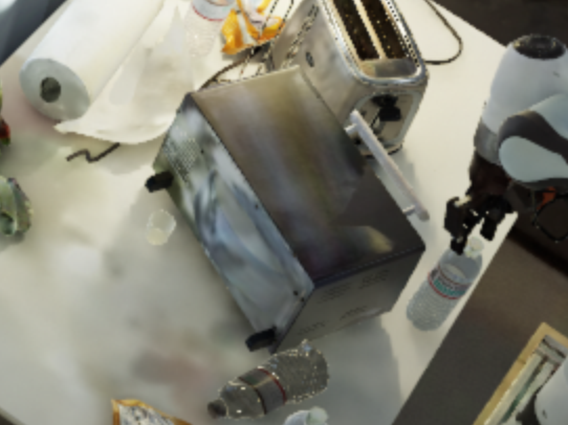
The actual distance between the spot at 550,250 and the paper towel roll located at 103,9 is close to 1.53m.
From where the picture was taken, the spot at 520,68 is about 2.39m away.
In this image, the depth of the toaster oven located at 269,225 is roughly 2.54m.
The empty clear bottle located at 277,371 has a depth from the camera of 2.57m.
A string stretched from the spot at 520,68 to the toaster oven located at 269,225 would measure 0.42m.
